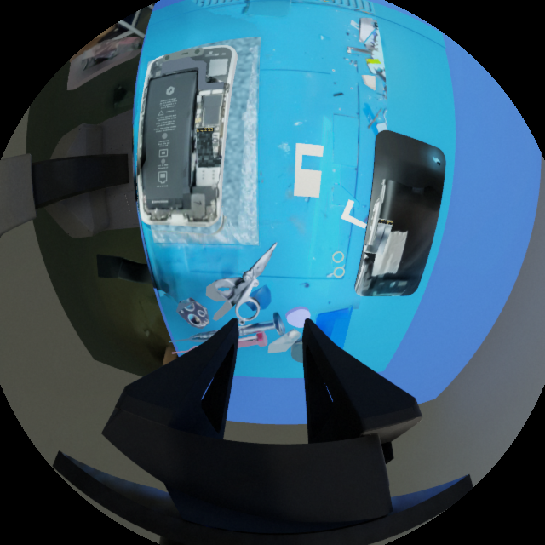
### Forward gap along the gripper's pointing direction between gripper tips and the bubble wrap sheet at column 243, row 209?
62 mm or so.

### Forward gap along the gripper's pointing direction between gripper tips and the blue repair mat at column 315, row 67?
64 mm or so.

### Forward gap along the gripper's pointing direction between gripper tips and the silver scissors?
59 mm or so.

### Forward gap along the gripper's pointing direction between gripper tips and the blue opening pick at column 263, row 300?
62 mm or so.

### Forward gap along the gripper's pointing direction between gripper tips and point column 154, row 138?
53 mm or so.

### Forward gap along the gripper's pointing direction between gripper tips and the black phone screen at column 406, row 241?
61 mm or so.

